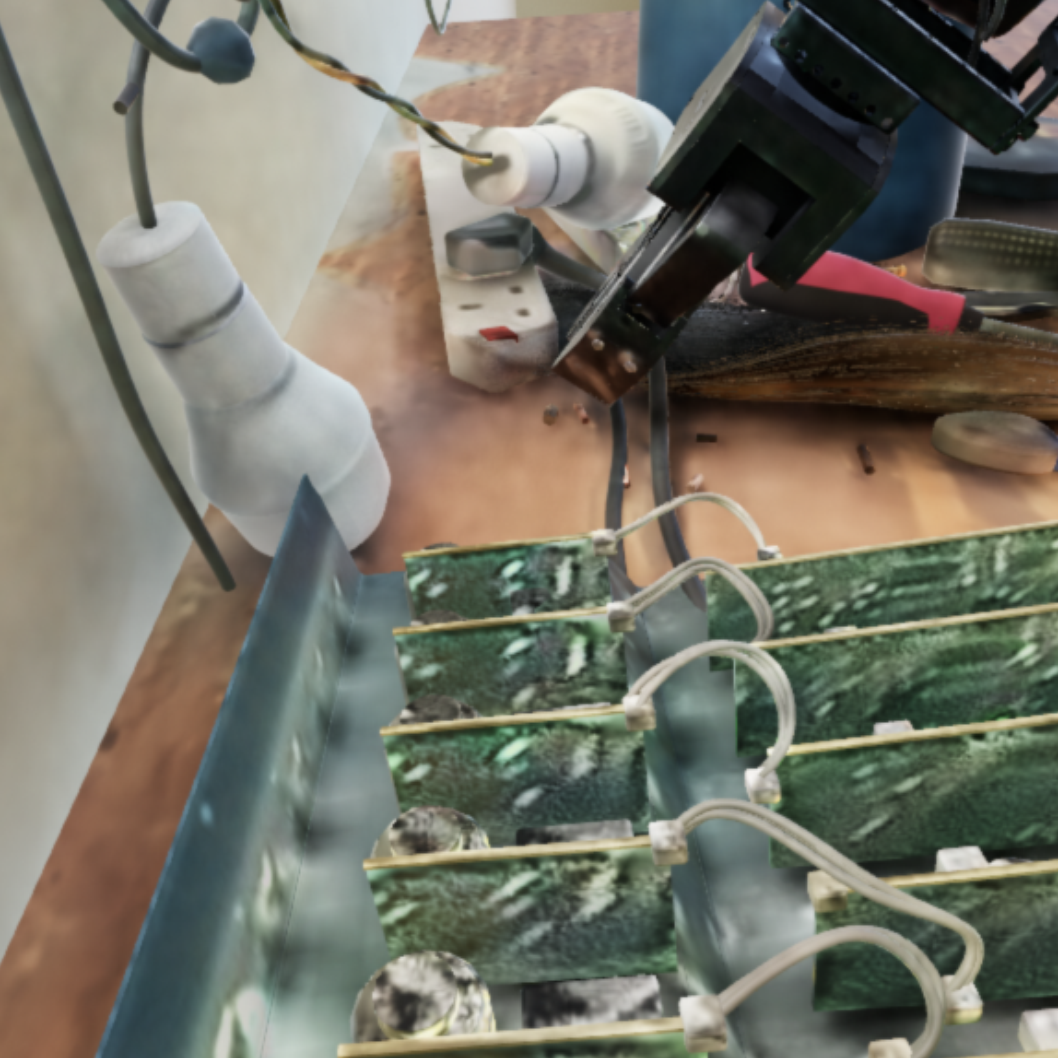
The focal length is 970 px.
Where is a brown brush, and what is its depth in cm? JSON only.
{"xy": [988, 378], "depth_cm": 36.5}
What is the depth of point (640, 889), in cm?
17.4
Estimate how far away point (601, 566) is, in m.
0.260
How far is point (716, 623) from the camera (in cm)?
26.9
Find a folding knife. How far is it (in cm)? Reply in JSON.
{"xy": [1023, 305], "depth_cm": 44.4}
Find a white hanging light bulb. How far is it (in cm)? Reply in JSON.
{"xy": [231, 391], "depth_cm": 28.8}
